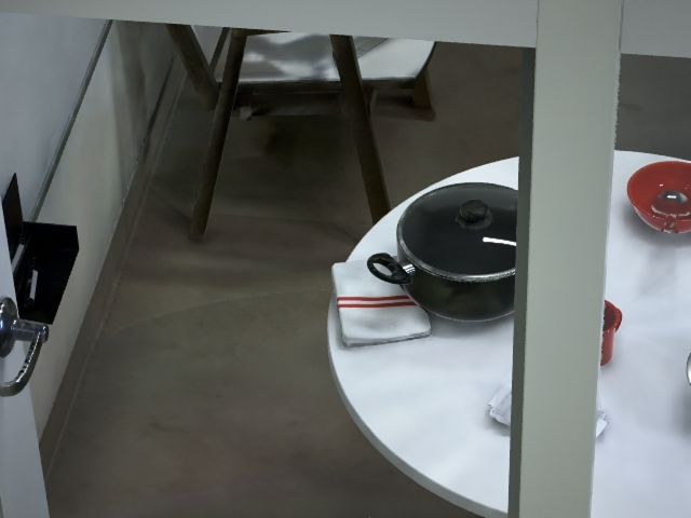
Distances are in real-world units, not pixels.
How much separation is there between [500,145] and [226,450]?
1.128 metres

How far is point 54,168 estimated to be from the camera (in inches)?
175.65

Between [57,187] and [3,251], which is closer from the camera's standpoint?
[3,251]

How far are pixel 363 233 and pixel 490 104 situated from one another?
54.9 cm

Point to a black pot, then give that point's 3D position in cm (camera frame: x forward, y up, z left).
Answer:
[435,286], at (380.9, -4.4, -14.5)

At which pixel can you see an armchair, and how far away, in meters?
[384, 67], 4.930 meters

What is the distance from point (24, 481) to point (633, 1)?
6.757 feet

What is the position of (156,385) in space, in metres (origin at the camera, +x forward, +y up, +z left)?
(4.833, -0.258, 0.386)

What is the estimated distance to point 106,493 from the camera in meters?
4.606

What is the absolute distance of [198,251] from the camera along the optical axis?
514.9cm

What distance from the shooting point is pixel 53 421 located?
183.45 inches

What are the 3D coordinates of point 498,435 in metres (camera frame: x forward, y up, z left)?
(3.669, -0.273, -0.236)

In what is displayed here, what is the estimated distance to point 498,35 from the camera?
1.878 m

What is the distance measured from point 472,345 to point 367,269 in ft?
0.757

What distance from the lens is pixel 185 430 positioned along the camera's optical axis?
473.4 centimetres

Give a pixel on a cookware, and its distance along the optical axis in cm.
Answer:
(470, 225), 383.2 cm

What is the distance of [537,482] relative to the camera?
2200mm

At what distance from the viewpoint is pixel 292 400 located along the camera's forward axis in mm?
4790

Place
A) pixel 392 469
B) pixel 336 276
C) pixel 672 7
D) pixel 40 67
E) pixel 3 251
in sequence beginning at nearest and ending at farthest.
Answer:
pixel 672 7 → pixel 3 251 → pixel 336 276 → pixel 40 67 → pixel 392 469

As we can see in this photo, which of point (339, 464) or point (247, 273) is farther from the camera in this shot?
point (247, 273)
